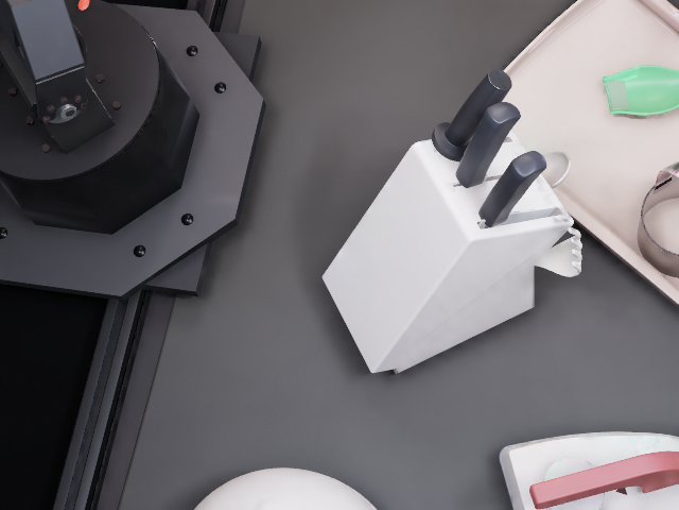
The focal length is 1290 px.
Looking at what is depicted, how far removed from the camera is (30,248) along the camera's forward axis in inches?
32.08

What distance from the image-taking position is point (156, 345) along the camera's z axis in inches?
31.77

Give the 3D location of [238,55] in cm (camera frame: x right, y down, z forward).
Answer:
(-6.7, -13.2, 85.5)

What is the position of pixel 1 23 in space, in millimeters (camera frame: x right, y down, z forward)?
(-180, -123, 689)

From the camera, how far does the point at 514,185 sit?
2.076 feet

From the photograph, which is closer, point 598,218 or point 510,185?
point 510,185

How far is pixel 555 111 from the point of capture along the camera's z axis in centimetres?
82.9

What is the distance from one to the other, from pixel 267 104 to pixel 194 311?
0.15 meters

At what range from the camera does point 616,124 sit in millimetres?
819

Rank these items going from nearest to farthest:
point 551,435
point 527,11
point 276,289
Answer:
point 551,435, point 276,289, point 527,11

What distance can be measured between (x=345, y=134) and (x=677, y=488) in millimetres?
308

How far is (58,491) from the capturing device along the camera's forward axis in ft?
2.49

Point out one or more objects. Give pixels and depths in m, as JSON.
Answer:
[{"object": "grey cylinder", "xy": [664, 266], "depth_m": 0.765}, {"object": "dark knife handle", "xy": [494, 125], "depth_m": 0.641}, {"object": "white utensil", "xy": [566, 253], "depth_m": 0.712}]

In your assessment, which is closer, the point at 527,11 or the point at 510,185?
the point at 510,185

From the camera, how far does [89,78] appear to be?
768 mm

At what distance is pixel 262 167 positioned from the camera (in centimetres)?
84.5

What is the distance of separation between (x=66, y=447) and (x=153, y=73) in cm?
23.3

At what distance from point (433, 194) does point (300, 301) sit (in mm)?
157
